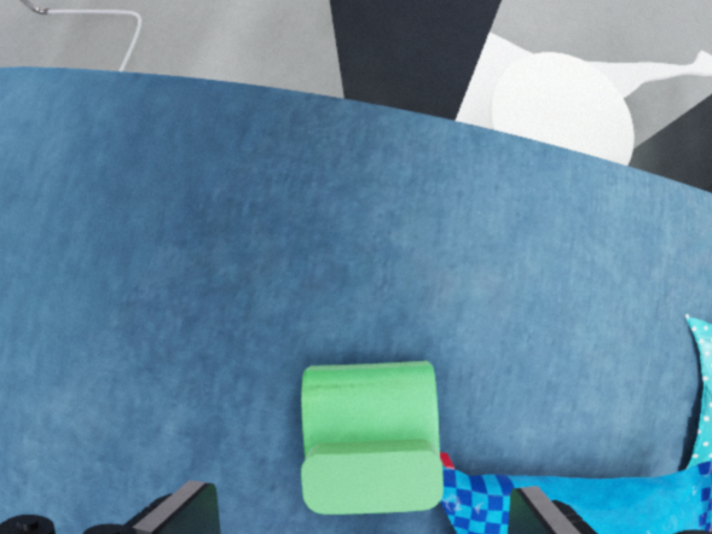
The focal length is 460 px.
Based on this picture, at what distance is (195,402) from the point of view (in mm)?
245

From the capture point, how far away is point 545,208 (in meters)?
0.246

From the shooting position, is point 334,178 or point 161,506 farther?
point 334,178

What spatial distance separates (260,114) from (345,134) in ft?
0.173

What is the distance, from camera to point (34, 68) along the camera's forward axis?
0.908ft

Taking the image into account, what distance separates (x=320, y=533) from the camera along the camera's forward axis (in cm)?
23.4

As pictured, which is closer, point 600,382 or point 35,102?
point 600,382

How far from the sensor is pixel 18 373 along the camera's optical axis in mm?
251

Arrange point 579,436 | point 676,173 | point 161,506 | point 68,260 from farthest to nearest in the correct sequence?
point 676,173
point 68,260
point 579,436
point 161,506

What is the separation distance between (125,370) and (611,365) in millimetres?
283

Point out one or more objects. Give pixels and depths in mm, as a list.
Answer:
- green block (392,421): 204 mm

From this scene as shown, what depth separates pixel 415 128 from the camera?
0.254m

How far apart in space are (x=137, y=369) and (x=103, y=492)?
3.51 inches

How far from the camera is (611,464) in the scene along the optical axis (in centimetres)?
22.9

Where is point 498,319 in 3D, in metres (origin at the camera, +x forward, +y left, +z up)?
(0.241, -0.077, -0.029)

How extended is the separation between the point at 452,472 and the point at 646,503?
100 millimetres

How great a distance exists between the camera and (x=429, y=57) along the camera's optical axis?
41.0 centimetres

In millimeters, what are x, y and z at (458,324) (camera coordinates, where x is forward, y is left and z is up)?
(242, -54, -31)
